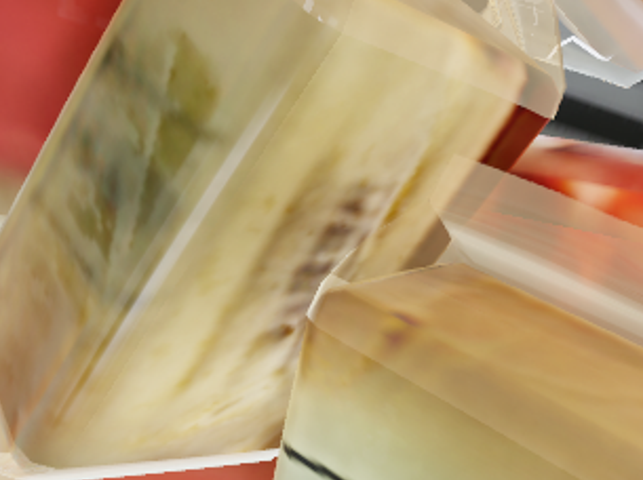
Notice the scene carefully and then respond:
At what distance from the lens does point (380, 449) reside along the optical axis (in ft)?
0.34

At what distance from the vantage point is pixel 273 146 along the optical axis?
0.09 m

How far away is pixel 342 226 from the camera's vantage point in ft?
0.34

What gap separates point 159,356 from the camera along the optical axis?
0.10 metres

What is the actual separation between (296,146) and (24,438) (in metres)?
0.04

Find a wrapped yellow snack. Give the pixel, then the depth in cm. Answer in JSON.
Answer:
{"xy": [310, 125], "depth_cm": 9.0}

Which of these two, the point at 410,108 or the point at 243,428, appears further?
the point at 243,428

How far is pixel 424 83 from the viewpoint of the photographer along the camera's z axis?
0.10 meters

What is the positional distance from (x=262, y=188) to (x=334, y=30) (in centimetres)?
1.8

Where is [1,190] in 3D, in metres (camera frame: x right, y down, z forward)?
(-0.045, -0.007, 0.135)

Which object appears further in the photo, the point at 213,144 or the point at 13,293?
the point at 13,293

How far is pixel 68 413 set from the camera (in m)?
0.10

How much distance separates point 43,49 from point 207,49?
0.04m

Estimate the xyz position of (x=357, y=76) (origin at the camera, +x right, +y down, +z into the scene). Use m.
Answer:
(0.003, -0.016, 0.089)

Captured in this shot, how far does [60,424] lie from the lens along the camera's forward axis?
0.338 feet

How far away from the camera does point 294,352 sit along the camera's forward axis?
11.8 centimetres
